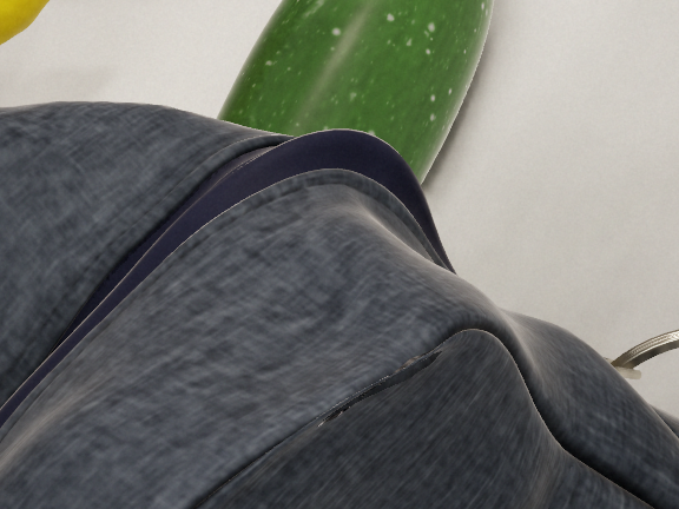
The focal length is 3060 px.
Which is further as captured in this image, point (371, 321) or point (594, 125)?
point (594, 125)

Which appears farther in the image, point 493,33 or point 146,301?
point 493,33

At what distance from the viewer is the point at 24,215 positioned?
0.44 metres

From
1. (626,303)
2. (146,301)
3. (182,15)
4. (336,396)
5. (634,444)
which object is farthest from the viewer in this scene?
(182,15)

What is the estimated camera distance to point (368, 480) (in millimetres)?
398

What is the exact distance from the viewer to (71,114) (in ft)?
1.48

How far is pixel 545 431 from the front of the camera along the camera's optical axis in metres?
0.43

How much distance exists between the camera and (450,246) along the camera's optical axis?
2.099 ft

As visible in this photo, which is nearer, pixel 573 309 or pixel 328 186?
pixel 328 186

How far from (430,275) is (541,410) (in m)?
0.03

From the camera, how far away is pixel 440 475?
16.09 inches

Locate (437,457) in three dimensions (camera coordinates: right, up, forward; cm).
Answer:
(1.3, -2.7, 40.6)

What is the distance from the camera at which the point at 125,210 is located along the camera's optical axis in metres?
0.44

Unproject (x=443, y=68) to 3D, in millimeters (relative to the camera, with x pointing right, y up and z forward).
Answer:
(22, 39, 639)

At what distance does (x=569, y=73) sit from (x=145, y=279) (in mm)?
245

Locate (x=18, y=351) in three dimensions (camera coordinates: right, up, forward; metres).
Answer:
(-0.046, -0.014, 0.440)

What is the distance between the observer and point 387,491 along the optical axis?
1.321 feet

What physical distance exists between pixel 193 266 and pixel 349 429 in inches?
1.55

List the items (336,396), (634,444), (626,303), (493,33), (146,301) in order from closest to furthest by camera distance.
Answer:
(336,396)
(146,301)
(634,444)
(626,303)
(493,33)

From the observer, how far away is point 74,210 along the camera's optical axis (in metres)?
0.44

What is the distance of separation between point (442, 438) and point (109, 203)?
0.07 meters

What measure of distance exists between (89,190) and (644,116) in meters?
0.21

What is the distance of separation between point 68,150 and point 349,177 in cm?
4.4
